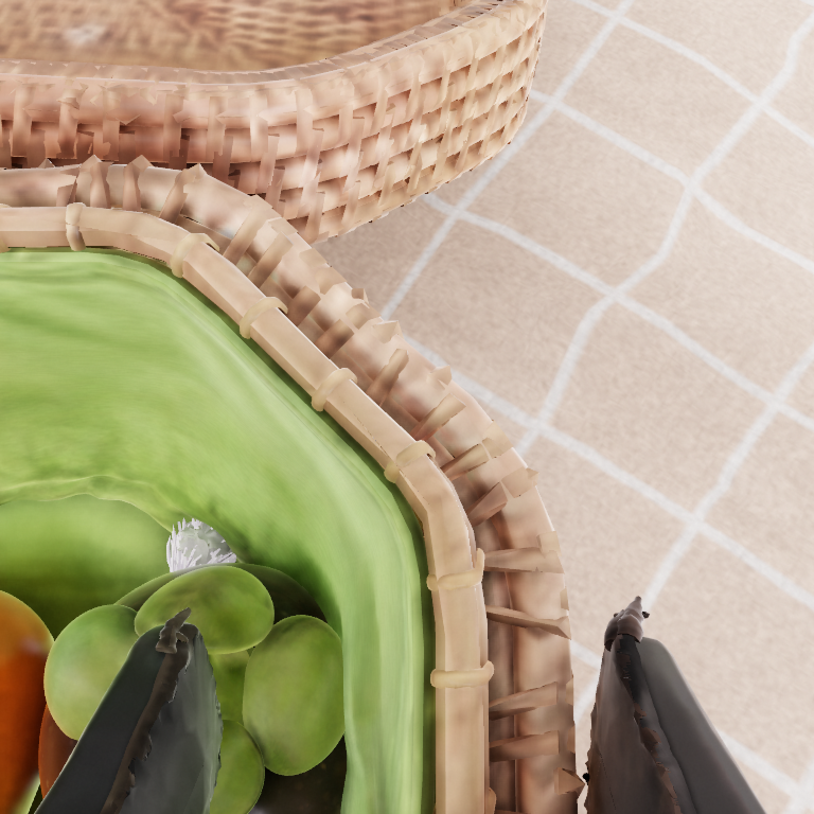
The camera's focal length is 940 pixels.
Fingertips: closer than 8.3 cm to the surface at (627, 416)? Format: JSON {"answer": false}
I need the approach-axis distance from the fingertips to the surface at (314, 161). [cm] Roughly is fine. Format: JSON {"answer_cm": 8}
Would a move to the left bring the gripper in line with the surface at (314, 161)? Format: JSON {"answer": true}
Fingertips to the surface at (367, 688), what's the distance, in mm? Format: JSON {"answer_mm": 17}
